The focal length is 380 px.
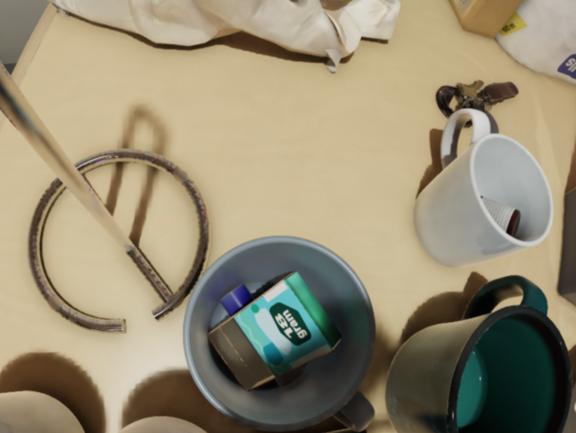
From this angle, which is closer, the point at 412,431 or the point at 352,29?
the point at 412,431

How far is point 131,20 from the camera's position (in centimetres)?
27.9

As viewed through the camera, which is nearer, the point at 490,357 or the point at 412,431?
the point at 412,431

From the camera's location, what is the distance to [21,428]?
12.5cm

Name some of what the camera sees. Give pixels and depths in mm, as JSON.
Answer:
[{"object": "dark mug", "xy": [509, 378], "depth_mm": 230}]

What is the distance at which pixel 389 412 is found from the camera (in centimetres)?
23.4

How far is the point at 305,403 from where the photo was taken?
0.17 meters

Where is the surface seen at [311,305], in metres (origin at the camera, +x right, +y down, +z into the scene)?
(0.012, 0.044, 0.191)

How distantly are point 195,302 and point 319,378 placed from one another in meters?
0.09

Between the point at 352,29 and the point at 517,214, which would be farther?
the point at 352,29

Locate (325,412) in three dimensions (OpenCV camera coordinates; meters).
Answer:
(0.019, 0.085, 0.154)

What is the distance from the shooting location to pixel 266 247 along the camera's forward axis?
7.05 inches

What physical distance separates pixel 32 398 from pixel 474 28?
1.790 ft

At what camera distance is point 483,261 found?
25.2 centimetres

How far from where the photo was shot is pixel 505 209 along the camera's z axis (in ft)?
0.80

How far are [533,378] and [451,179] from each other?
143mm

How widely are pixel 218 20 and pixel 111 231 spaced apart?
0.19m

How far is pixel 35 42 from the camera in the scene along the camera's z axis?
29.3 centimetres
